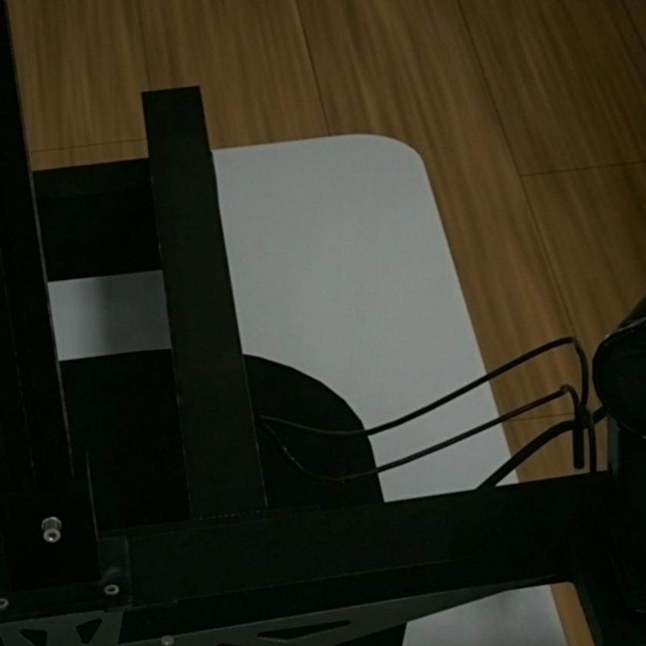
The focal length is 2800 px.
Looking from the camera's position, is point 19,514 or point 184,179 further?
point 184,179

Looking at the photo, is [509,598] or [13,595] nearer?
[13,595]

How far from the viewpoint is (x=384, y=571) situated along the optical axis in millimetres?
1359

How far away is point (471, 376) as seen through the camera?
1753mm

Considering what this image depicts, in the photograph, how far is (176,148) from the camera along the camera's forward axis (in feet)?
5.910

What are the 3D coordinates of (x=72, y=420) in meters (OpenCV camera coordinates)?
(-0.155, 0.060, 1.733)

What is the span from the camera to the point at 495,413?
1.721 metres

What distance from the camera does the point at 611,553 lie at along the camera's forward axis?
4.367 feet

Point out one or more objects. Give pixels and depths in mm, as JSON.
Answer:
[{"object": "wire", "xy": [516, 457], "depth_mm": 1555}]

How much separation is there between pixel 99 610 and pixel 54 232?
0.548m

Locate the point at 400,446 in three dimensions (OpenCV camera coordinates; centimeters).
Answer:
(4.7, 7.5, 169.7)

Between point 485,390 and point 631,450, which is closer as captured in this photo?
point 631,450

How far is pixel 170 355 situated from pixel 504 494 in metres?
0.433

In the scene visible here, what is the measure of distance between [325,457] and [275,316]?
0.164 metres

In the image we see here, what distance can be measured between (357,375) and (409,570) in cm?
41.1

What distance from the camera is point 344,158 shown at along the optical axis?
198.4 cm

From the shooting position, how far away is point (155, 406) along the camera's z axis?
1741 millimetres

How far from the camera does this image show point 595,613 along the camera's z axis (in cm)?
131.8
